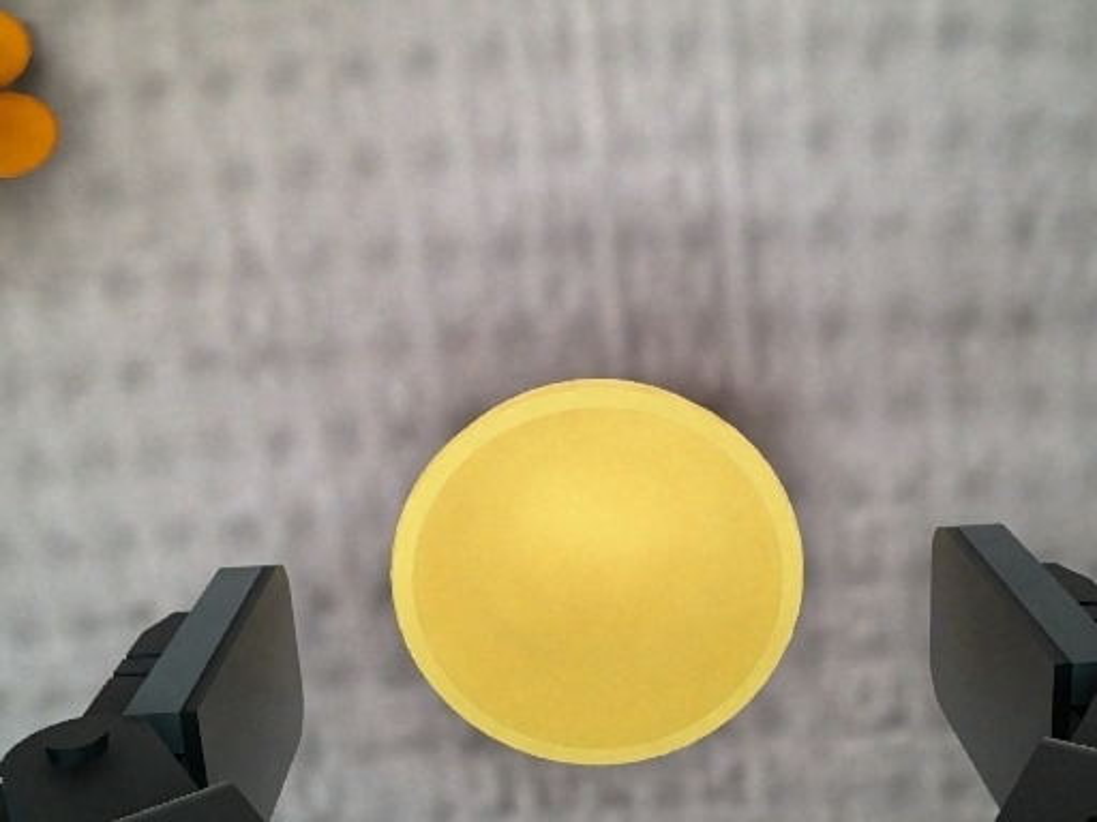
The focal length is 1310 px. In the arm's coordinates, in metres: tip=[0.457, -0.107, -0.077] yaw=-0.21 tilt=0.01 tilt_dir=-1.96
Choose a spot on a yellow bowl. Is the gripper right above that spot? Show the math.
Yellow bowl: at (547, 538)
Spot straight below the gripper: (605, 547)
Error right in the picture ≈ -0.007 m
Error up in the picture ≈ 0.001 m
Picture right, in the arm's axes = (cos(yaw), sin(yaw)) = (cos(-0.21), sin(-0.21)) = (0.978, -0.208)
Picture up, in the arm's axes = (-sin(yaw), cos(yaw)) = (0.208, 0.978)
Move = error right × picture right + error up × picture up = -0.007 × (0.978, -0.208) + 0.001 × (0.208, 0.978) = (-0.007, 0.002) m
Target = tip + move = (0.457, -0.107) + (-0.007, 0.002) = (0.450, -0.105) m
Length of the move = √((-0.007)² + 0.002²) = 0.007 m
Lined up (within 0.02 m)? 0.007 < 0.02, so yes
